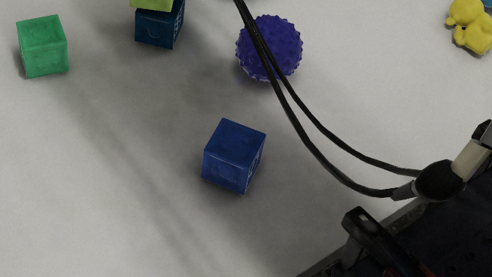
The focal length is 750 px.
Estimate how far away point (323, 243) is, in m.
0.813
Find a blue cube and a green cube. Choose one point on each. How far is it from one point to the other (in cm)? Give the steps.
Blue cube: at (234, 146), depth ≈ 83.5 cm
Green cube: at (45, 31), depth ≈ 94.7 cm
Offset across the image ≈ 26.1 cm
Depth offset = 94.7 - 83.5 = 11.2 cm
Straight-line distance = √(offset across the image² + depth offset²) = √(26.1² + 11.2²) = 28.4 cm
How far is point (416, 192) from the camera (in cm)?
40.3
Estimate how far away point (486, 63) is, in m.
1.008
